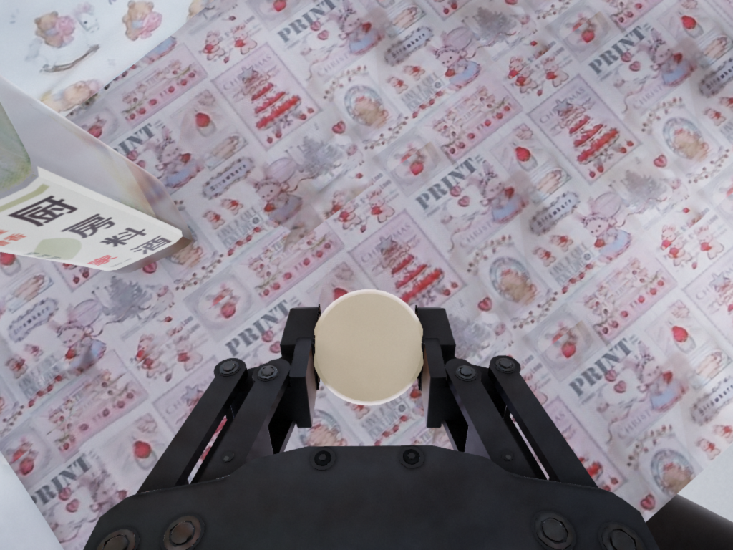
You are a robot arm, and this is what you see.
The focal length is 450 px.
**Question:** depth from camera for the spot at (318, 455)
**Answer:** From where the picture was taken, the spot at (318, 455) is about 8.3cm away.

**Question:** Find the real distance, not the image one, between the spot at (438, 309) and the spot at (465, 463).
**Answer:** The direct distance between the spot at (438, 309) and the spot at (465, 463) works out to 5.3cm.

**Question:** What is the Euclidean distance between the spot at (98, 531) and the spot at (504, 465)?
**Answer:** distance from the spot at (98, 531) to the spot at (504, 465) is roughly 7.2cm

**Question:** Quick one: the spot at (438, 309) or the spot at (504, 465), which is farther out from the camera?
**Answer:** Of the spot at (504, 465) and the spot at (438, 309), the more remote from the camera is the spot at (438, 309).

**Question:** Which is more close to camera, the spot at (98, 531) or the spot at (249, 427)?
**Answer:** Depth-wise, of the spot at (98, 531) and the spot at (249, 427), the nearer is the spot at (98, 531).

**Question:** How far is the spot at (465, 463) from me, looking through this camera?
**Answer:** As far as I can tell, the spot at (465, 463) is 8.2cm from the camera.

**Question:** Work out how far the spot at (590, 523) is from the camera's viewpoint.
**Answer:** The camera's distance to the spot at (590, 523) comes out to 7.2cm.

